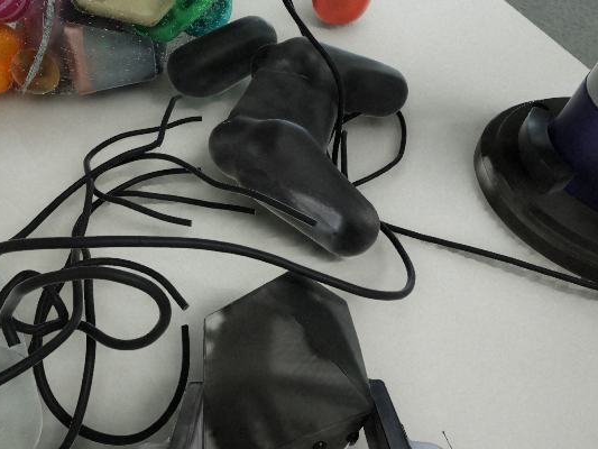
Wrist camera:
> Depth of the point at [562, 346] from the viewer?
198 mm
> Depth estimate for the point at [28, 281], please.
104 mm
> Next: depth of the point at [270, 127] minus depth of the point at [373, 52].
-159 mm
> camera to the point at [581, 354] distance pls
196 mm
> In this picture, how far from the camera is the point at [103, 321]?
191 mm
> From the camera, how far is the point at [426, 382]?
183 mm
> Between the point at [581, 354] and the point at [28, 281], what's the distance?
233 mm
